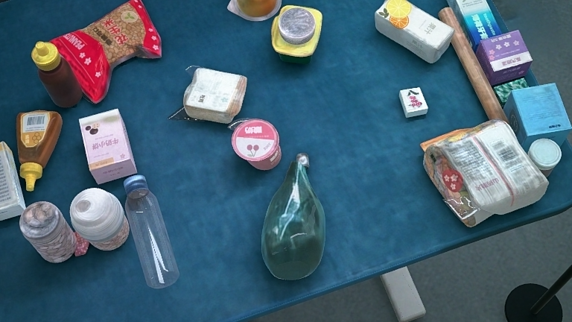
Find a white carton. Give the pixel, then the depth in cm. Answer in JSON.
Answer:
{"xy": [402, 17], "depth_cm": 135.8}

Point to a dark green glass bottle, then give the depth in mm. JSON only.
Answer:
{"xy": [292, 218], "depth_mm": 1173}

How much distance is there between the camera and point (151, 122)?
1.348 meters

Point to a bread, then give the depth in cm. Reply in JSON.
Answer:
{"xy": [210, 103], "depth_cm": 131.3}

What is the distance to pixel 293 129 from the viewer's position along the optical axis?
1336 mm

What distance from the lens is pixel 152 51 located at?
4.537 feet

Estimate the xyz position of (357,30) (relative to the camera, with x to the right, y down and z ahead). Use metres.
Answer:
(0.126, -0.231, 1.416)

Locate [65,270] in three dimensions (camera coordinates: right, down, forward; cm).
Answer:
(-34.3, 17.0, 124.1)

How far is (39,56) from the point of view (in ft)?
4.089

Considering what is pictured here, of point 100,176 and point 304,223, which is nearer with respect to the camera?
point 304,223

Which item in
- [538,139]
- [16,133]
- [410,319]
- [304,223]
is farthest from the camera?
[410,319]

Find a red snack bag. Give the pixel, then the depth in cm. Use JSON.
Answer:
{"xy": [91, 58], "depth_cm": 136.6}

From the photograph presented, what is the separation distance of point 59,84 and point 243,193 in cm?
34.7

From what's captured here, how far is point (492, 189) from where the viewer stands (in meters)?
1.199

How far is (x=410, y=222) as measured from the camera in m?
1.260

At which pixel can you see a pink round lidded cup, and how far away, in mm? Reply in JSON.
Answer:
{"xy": [252, 148], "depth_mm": 1258}

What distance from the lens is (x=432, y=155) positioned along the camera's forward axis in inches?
48.80

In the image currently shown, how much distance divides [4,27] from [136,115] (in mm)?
314

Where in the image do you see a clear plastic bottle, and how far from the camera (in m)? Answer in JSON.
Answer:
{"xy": [161, 267], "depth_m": 1.185}

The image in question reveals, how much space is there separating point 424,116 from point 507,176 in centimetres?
19.3

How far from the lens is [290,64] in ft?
4.561

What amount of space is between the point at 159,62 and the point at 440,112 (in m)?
0.495

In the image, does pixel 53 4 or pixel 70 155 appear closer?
pixel 70 155
